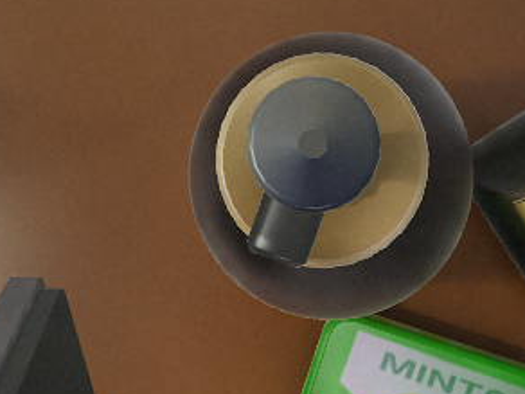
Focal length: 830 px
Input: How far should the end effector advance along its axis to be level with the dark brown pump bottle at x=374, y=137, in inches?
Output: about 0.7in
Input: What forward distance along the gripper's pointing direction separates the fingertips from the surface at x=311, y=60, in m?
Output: about 0.055m
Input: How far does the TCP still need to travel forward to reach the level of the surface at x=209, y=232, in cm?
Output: about 8.1cm
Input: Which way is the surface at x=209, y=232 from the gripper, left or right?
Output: left
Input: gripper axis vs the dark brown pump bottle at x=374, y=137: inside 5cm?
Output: yes
